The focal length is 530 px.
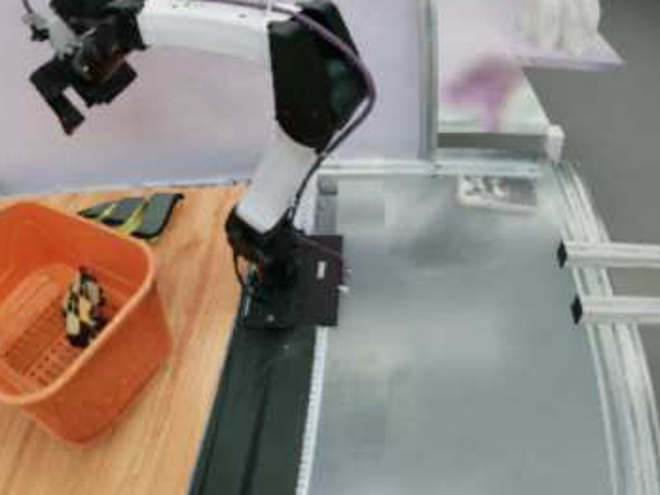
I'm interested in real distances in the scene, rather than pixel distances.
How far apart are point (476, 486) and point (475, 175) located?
57.1 centimetres

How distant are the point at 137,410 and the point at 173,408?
0.053m

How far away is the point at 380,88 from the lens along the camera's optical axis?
36.25 inches

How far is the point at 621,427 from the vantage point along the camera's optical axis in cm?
61.1

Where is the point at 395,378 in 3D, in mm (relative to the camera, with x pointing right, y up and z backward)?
(90, -169, -690)

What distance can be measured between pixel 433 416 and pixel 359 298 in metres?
0.214

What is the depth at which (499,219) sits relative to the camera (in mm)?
886

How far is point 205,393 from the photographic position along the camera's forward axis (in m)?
0.689

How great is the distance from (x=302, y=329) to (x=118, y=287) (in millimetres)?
294

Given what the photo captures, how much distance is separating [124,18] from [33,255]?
0.502 meters

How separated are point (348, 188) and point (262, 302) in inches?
12.05

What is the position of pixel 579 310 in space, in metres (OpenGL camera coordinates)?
(0.363, -0.078, -0.714)

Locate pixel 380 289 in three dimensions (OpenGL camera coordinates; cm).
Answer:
(7.6, -6.1, -79.7)

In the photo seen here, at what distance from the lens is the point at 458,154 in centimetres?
101.4

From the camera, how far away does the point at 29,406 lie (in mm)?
523

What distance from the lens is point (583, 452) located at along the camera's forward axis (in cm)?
59.6

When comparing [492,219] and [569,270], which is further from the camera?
[492,219]

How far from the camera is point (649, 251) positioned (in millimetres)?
786

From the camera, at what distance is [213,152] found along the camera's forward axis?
104.6 centimetres
